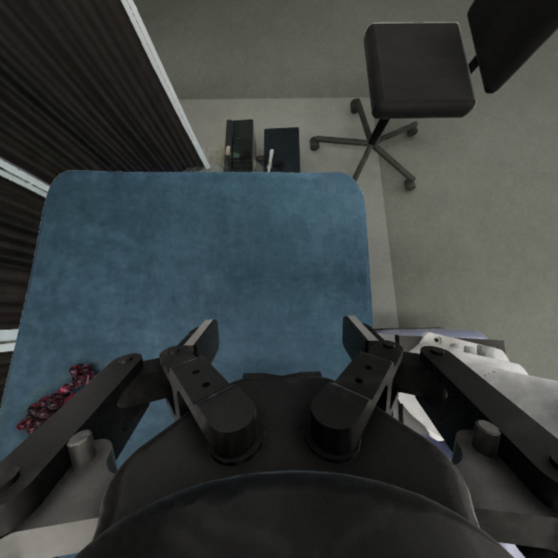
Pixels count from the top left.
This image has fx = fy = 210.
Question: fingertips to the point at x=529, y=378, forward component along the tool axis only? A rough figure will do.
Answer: about 7 centimeters

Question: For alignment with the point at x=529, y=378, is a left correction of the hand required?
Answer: no

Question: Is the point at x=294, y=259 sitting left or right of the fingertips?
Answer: right

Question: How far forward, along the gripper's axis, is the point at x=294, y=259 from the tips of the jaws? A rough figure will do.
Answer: about 31 centimeters

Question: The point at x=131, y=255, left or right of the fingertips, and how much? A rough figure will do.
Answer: 31 centimeters left

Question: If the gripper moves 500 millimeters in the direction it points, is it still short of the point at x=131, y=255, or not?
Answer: no

